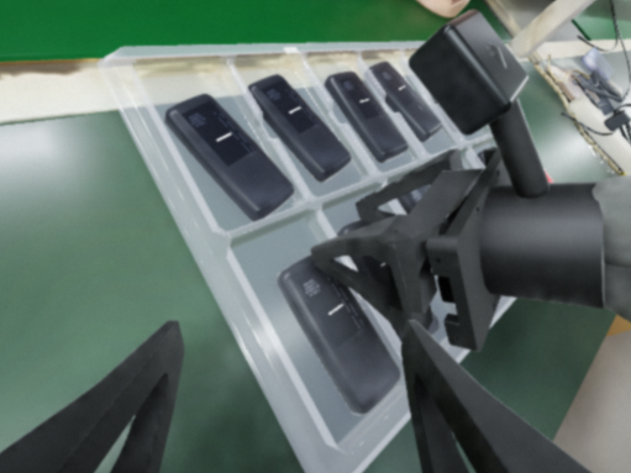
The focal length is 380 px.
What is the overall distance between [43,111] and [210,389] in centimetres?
20.6

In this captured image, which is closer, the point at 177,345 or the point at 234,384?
the point at 177,345

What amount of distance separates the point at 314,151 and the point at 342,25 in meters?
0.254

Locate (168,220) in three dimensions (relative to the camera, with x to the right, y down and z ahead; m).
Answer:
(-0.099, -0.011, 0.253)

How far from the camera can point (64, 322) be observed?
0.202 m

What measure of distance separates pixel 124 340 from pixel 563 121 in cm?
80.1

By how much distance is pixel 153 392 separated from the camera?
0.109 m

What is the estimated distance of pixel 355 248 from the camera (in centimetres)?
20.3

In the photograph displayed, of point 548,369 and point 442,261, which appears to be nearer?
point 442,261

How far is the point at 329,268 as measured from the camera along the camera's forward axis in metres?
0.239

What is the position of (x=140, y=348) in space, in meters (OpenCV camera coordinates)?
(-0.046, 0.029, 0.100)

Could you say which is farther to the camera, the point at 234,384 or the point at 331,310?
the point at 331,310

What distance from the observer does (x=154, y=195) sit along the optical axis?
0.255 metres

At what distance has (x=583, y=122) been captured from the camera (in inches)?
28.83

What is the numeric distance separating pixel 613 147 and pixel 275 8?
68.0cm

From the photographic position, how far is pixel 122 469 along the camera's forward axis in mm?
99

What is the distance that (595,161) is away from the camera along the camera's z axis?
2.306 ft
